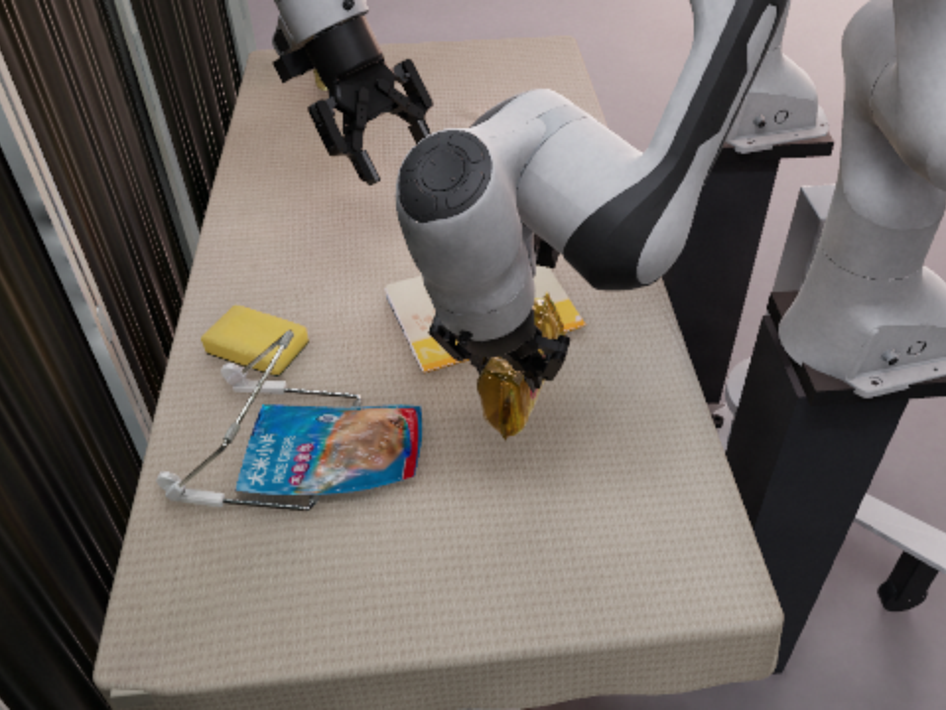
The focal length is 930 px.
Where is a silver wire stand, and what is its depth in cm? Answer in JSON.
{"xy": [239, 381], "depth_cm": 106.0}
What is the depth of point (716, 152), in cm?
66.5
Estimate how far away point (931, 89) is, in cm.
78.9
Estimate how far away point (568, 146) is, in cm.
66.9
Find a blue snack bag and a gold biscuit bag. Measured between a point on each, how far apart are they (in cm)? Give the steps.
Blue snack bag: pixel (343, 460), depth ≈ 96.3 cm
Gold biscuit bag: pixel (509, 395), depth ≈ 89.6 cm
Offset in the image plane ≈ 18.6 cm
Depth offset = 96.3 − 89.6 = 6.7 cm
Distance = √(offset in the image plane² + depth offset²) = √(18.6² + 6.7²) = 19.8 cm
